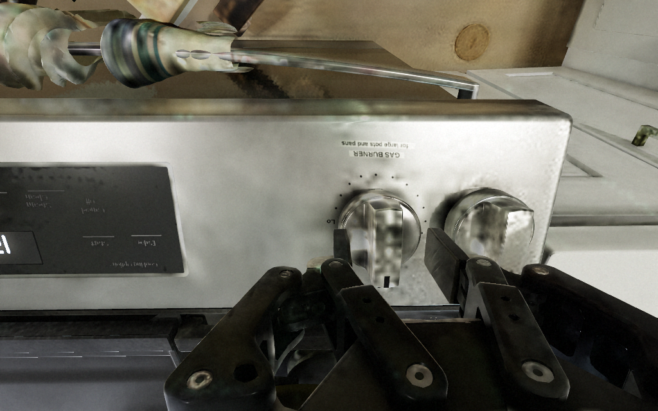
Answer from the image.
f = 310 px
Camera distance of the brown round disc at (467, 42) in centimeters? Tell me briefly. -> The depth is 95.2 cm.
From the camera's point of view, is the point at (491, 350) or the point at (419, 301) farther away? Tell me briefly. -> The point at (419, 301) lies farther out.
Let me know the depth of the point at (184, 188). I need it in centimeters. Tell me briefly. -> About 19.9 cm.
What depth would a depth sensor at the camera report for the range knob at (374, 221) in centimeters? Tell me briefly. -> Close to 16.7 cm.
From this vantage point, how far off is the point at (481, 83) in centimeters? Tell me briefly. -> Its depth is about 75.3 cm.
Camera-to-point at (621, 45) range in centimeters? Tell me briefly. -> It's roughly 70.3 cm from the lens.
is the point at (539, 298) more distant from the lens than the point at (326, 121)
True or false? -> false
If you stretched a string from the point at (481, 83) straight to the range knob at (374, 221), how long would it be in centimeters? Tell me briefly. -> About 74.5 cm apart.
